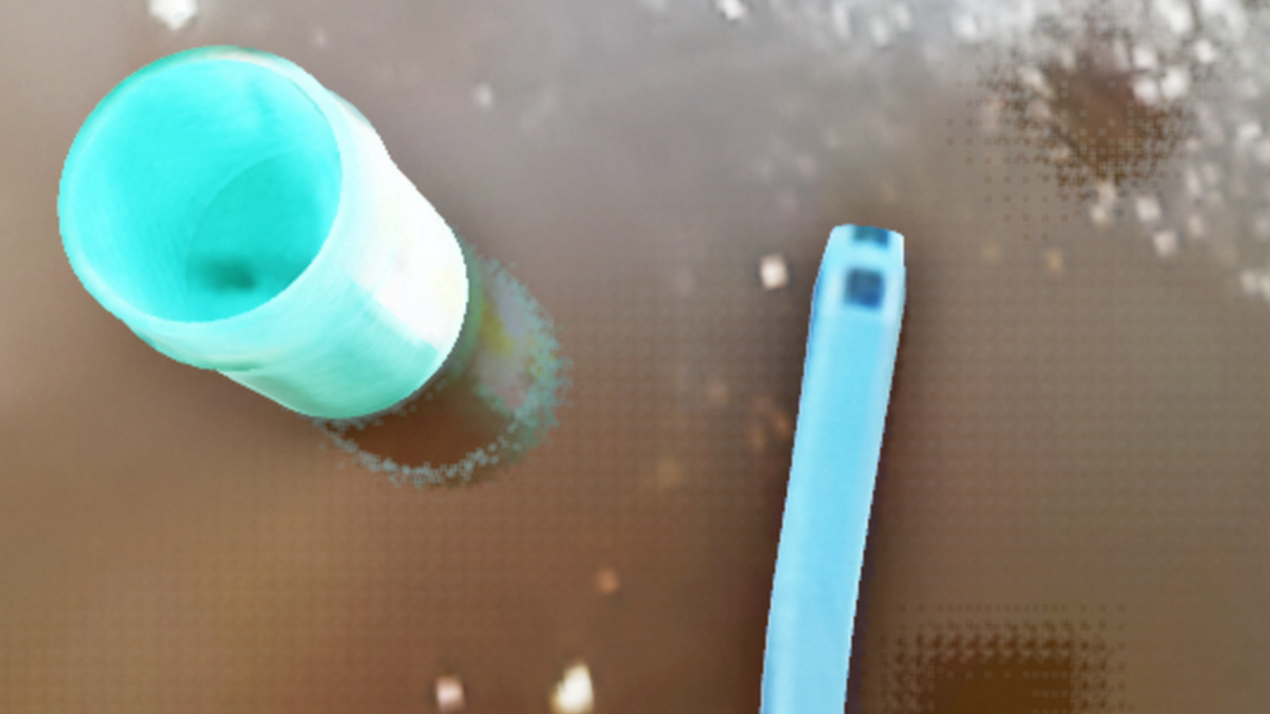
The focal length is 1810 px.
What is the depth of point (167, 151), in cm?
21.0
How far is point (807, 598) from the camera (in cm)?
21.4
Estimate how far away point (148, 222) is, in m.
0.212
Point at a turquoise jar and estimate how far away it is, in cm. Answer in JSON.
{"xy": [367, 289], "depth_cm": 20.1}
